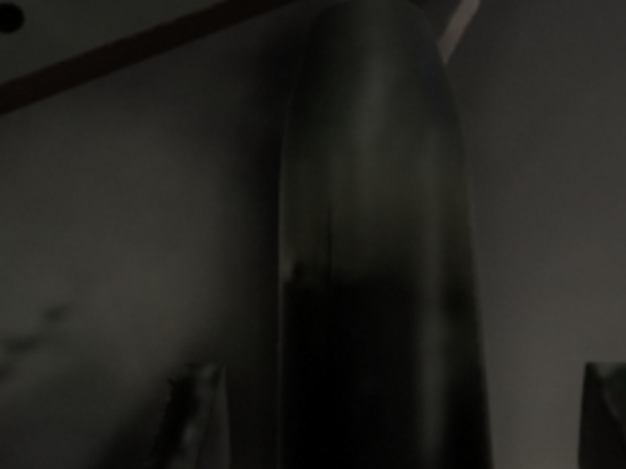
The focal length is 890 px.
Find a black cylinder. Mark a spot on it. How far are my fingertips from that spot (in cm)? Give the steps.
Where the fingertips would meet: pixel (400, 395), depth ≈ 15.6 cm
Black cylinder: pixel (401, 423), depth ≈ 14.8 cm
Ahead = object depth - fingertip depth = 14.8 - 15.6 = -0.8 cm
Right of the fingertips ≈ 0.0 cm
Down from the fingertips ≈ 0.2 cm
Straight-line distance = sqrt(ahead^2 + right^2 + down^2) = sqrt((-0.8)^2 + 0.0^2 + 0.2^2) = 0.8 cm
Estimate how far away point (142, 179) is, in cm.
18.8
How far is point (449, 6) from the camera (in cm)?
22.7
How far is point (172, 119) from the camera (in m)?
0.195
